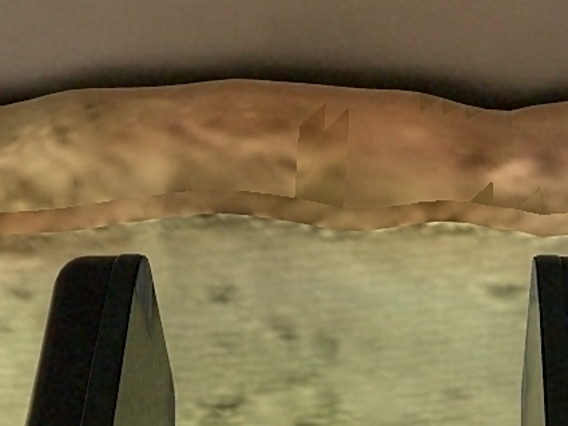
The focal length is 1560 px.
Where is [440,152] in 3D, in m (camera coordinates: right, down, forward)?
(0.014, -0.005, 0.135)

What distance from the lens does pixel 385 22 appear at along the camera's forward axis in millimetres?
142

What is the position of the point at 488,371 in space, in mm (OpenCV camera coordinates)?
(20, 15, 150)

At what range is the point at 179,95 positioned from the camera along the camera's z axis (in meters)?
0.140

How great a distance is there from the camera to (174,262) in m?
0.140

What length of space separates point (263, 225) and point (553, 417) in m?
0.040

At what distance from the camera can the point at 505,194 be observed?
13.4 cm

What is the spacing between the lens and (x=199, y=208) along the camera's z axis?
0.134 metres

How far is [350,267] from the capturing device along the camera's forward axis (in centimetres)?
13.9

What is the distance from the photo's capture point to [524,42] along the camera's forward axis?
0.143 meters

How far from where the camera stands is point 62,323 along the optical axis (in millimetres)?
113

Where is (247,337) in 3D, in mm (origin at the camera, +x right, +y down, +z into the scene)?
(-3, 12, 147)

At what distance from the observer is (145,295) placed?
0.119 meters
